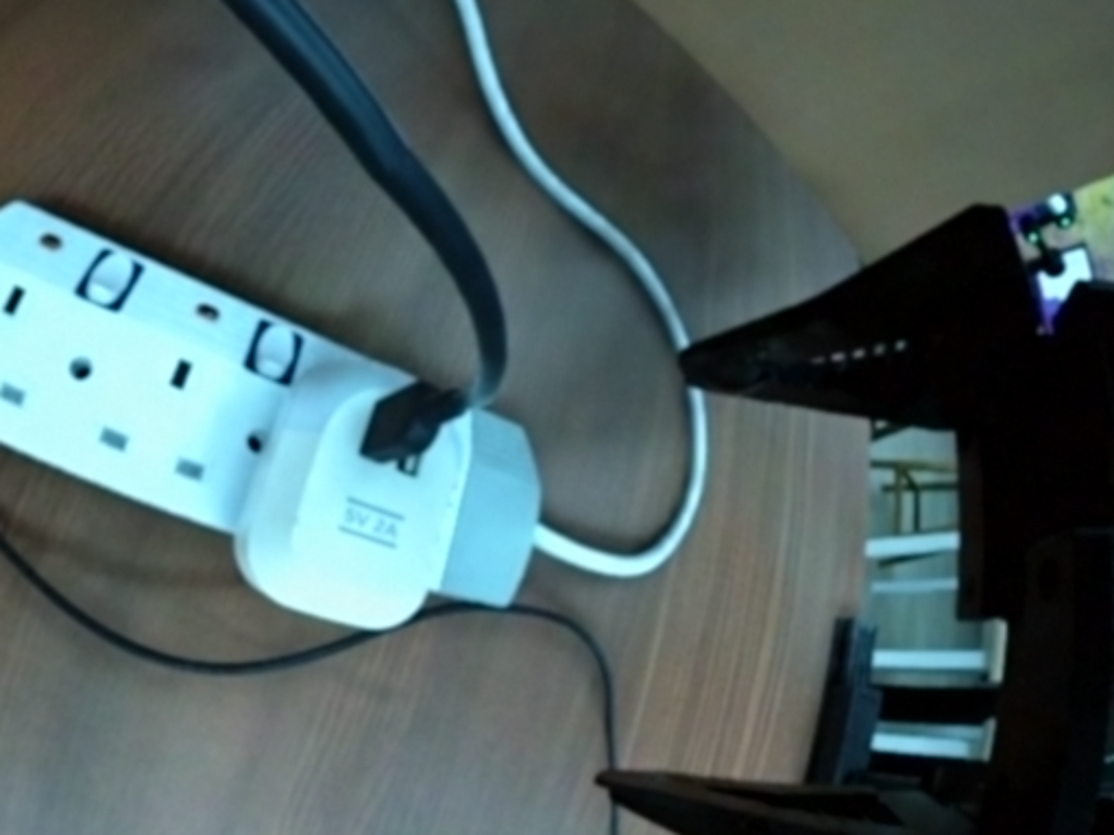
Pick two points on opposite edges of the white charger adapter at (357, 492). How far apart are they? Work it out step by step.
Physical size: about 5.0 cm
Edge pixels: (259, 460), (444, 521)
Size in the image = sqrt((444 - 259)^2 + (521 - 460)^2) = 195 px
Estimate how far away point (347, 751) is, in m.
0.170
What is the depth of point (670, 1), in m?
0.371
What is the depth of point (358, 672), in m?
0.179
